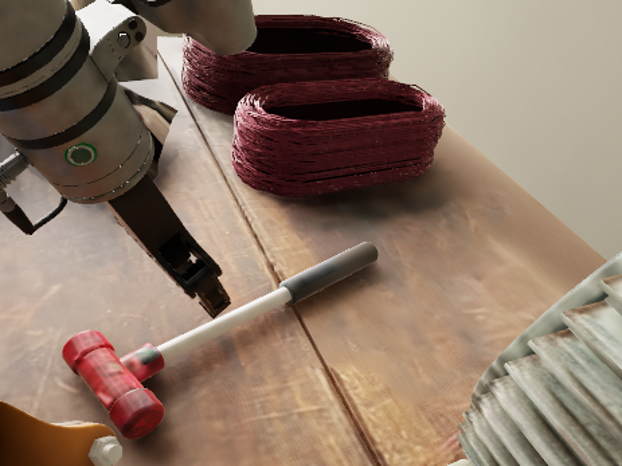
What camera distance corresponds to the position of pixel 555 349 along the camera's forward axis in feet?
0.884

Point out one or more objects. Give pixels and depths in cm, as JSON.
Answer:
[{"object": "red mallet", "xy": [135, 407], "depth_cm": 34.9}, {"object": "dark red wire coil", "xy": [341, 130], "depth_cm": 61.8}]

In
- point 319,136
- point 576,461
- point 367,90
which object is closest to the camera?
point 576,461

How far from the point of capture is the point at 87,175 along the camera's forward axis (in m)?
0.269

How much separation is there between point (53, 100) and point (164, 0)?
0.216 ft

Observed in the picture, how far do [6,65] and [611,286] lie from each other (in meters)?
0.275

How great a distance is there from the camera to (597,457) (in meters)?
0.242

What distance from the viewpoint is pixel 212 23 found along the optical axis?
0.871 ft

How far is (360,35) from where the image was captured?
3.005 ft

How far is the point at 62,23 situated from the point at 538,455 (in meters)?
0.292

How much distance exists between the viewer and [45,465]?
22.3 cm

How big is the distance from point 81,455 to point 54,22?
7.03 inches

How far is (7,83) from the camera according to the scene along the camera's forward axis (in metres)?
0.222

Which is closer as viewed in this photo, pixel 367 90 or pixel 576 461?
pixel 576 461

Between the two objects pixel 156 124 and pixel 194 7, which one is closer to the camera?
pixel 194 7

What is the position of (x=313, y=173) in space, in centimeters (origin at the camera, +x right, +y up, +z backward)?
(0.3, 6.4, -62.3)

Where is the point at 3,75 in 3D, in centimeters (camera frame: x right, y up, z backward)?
(-11.7, 5.9, -21.9)

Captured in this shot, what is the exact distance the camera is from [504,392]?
28.3cm
